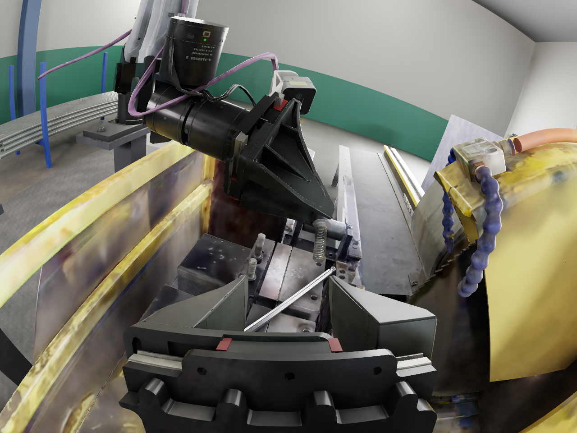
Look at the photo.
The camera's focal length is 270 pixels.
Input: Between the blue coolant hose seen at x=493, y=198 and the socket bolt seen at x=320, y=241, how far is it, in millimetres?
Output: 138 mm
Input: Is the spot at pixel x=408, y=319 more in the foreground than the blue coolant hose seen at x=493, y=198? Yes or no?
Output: yes
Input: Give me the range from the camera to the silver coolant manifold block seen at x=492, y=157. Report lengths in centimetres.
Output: 17.2 cm
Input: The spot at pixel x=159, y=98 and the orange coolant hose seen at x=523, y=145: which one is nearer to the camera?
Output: the orange coolant hose seen at x=523, y=145
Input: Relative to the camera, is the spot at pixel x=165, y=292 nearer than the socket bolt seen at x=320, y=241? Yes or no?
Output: no
